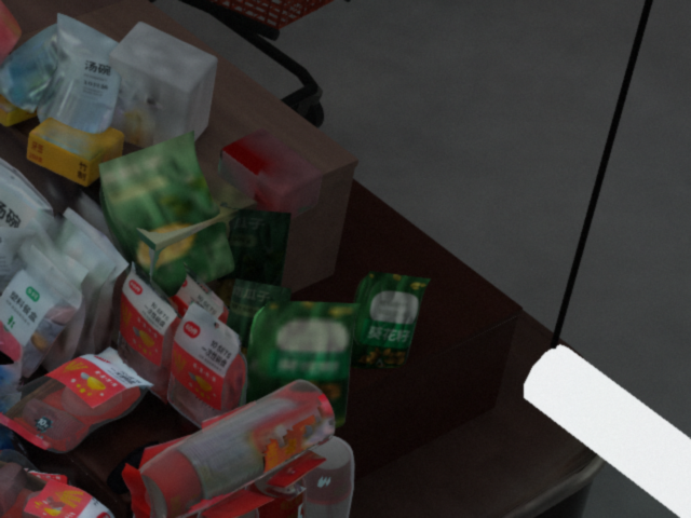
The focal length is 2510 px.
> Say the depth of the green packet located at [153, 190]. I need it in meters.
4.61 meters
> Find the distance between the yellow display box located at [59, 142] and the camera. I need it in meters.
4.64 meters
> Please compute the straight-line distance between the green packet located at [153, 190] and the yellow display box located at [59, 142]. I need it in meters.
0.20 meters
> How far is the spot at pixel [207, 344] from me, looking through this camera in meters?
4.48 meters
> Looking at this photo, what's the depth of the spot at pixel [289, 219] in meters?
4.69 meters
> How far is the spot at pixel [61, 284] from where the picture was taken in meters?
4.57 meters
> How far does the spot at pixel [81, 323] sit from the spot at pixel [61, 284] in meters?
0.09 meters
